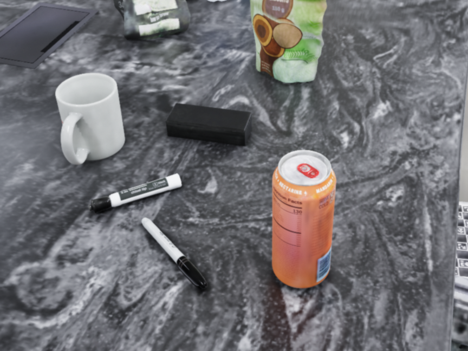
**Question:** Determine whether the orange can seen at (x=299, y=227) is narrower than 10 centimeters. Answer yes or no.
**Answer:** Yes.

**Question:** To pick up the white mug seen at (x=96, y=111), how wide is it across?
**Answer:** 8.0 centimeters.

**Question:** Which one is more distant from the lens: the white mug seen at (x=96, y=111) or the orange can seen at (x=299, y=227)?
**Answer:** The white mug.

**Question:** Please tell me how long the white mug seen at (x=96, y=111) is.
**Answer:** 12.4 centimeters.

